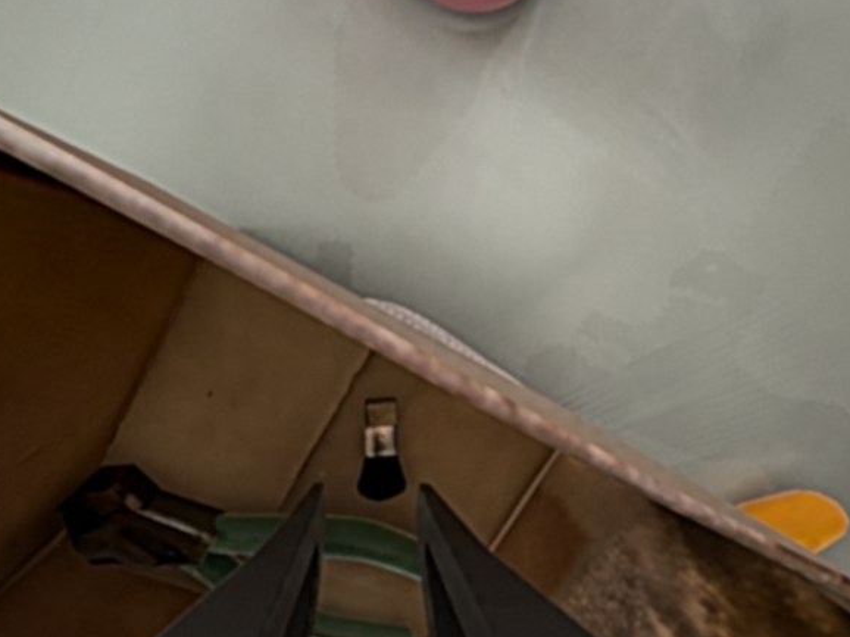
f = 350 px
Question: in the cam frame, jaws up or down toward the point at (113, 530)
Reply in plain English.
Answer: Go down to aim at the point at (113, 530).

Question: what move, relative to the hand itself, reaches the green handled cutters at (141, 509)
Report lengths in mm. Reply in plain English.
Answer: Shift 73 mm left, 10 mm down and 8 mm forward.

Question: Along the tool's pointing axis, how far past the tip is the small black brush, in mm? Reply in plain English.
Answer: Approx. 29 mm.

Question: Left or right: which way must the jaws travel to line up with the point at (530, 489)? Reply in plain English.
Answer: Right.

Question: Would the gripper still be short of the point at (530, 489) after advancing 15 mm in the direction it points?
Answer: yep

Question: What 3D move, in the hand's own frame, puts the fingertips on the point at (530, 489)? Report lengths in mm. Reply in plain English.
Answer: Using the gripper's own axes, the move from the fingertips to the point at (530, 489) is 67 mm right, 32 mm down and 36 mm forward.

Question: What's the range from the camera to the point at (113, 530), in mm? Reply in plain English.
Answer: Close to 109 mm.

